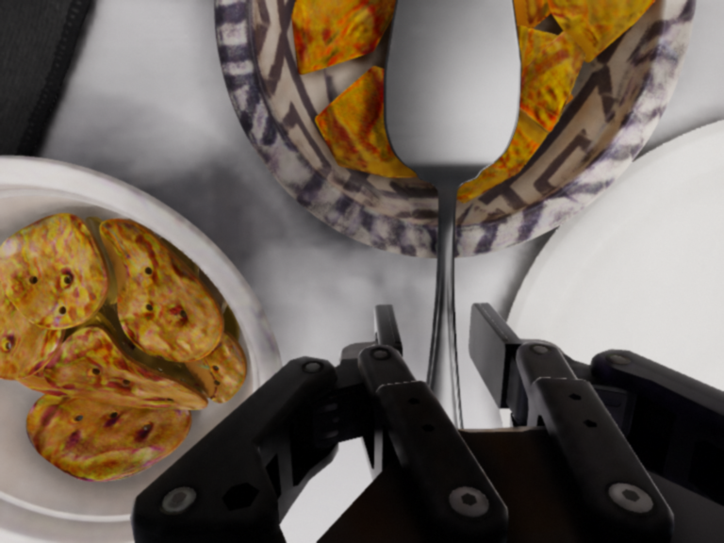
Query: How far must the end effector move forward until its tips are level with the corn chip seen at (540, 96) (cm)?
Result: 1.9 cm.
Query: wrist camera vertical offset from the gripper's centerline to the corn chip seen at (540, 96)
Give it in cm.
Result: 8.2 cm up.
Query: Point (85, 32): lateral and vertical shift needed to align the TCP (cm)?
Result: 13.2 cm left, 10.7 cm up.
